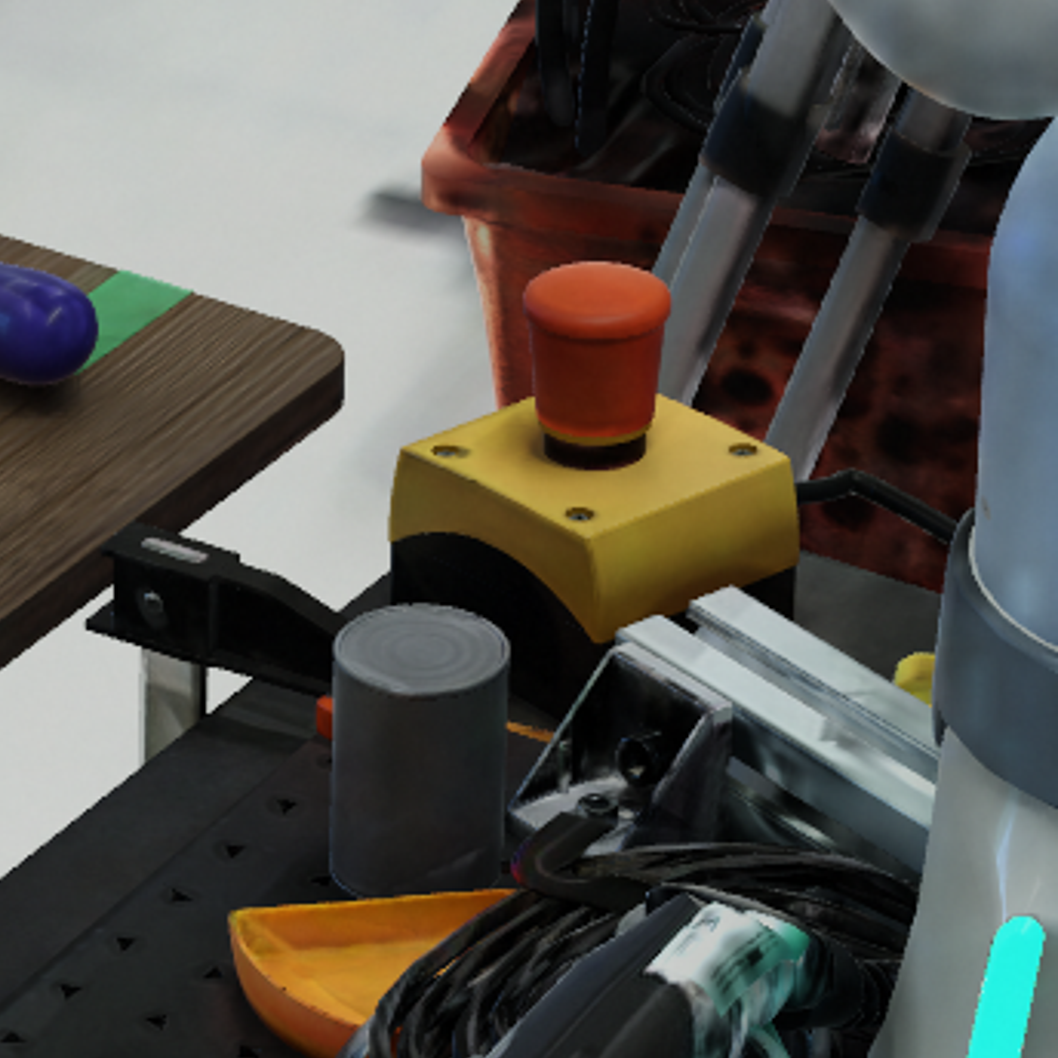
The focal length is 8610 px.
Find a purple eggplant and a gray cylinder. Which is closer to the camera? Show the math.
Purple eggplant: pixel (26, 346), depth ≈ 233.8 cm
Gray cylinder: pixel (413, 665), depth ≈ 207.9 cm
Comparison: 207.9 < 233.8
Closer: gray cylinder
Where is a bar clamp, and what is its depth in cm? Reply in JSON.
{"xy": [161, 604], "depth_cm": 218.8}
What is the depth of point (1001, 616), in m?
1.82
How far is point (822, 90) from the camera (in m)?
3.08
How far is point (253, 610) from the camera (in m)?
2.18
